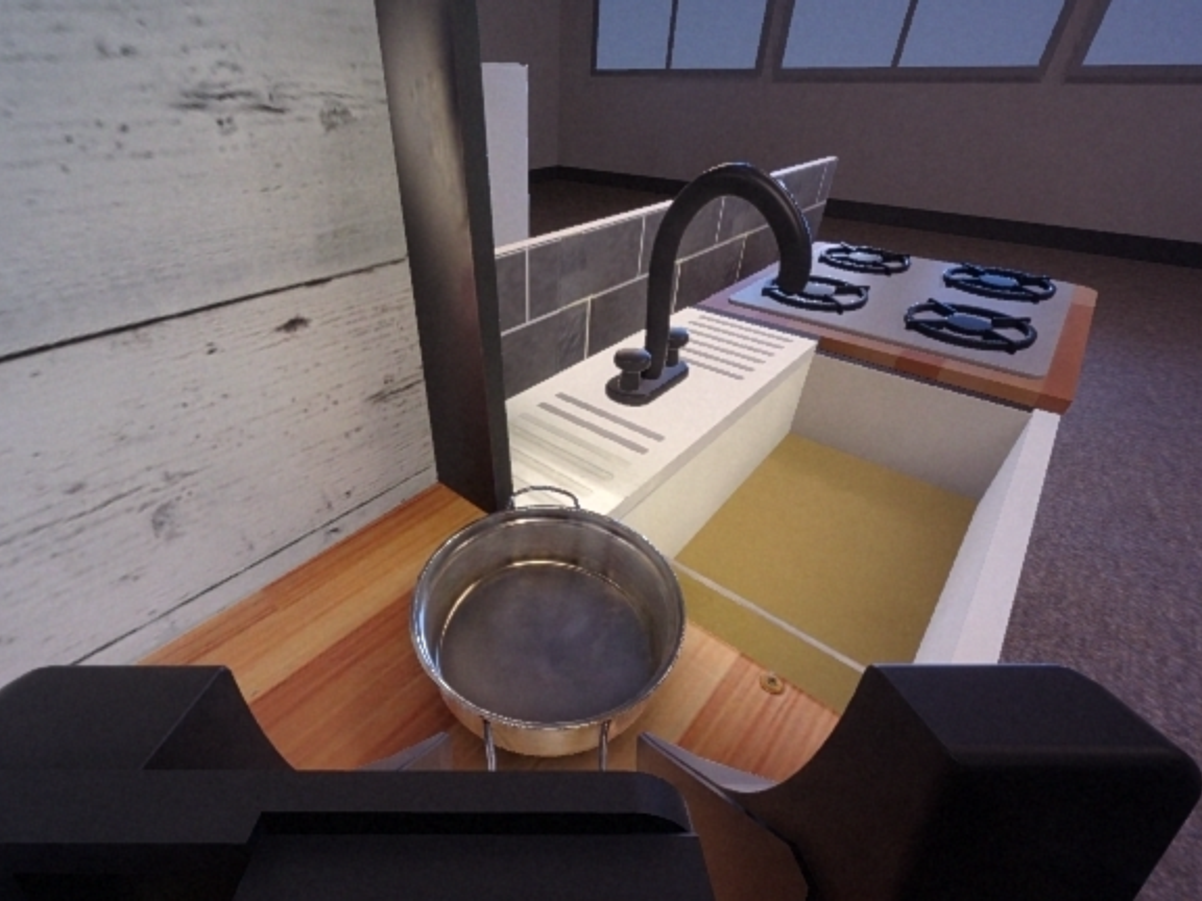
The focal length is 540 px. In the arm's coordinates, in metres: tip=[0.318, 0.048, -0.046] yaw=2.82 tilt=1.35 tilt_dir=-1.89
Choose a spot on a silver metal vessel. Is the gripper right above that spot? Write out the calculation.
Silver metal vessel: at (493, 610)
Going straight down, the gripper lands at: (543, 798)
Offset right in the image ~ -0.020 m
Offset up in the image ~ 0.069 m
Image right, in the arm's axes = (cos(yaw), sin(yaw)) = (cos(2.82), sin(2.82)) = (-0.949, 0.316)
Image up, in the arm's axes = (-sin(yaw), cos(yaw)) = (-0.316, -0.949)
Move = offset right * image right + offset up * image up = -0.020 * (-0.949, 0.316) + 0.069 * (-0.316, -0.949) = (-0.003, -0.072) m
Target = tip + move = (0.318, 0.048) + (-0.003, -0.072) = (0.315, -0.024) m
Distance to move = sqrt((-0.003)**2 + (-0.072)**2) = 0.072 m
Lined up (within 0.02 m)? 0.072 >= 0.02, so no
